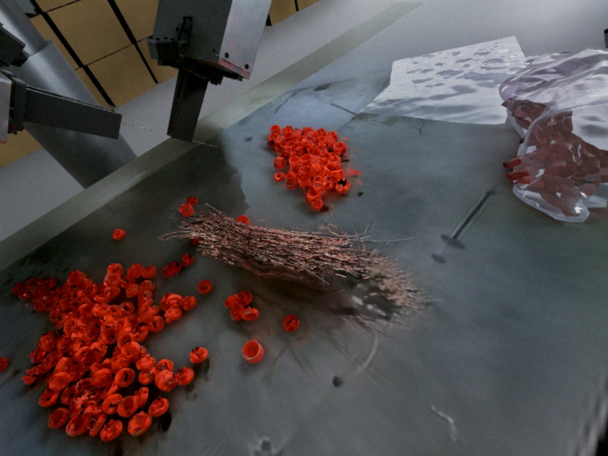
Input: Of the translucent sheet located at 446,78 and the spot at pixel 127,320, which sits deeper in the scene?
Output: translucent sheet located at 446,78
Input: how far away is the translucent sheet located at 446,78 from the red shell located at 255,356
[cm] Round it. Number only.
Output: 46
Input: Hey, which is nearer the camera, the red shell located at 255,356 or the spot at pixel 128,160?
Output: red shell located at 255,356
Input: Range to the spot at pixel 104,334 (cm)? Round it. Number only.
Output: 26
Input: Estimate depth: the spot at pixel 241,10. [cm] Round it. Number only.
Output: 29
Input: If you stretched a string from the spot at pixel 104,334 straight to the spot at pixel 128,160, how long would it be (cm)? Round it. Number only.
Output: 65
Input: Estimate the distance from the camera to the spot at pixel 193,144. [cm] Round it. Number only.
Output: 46
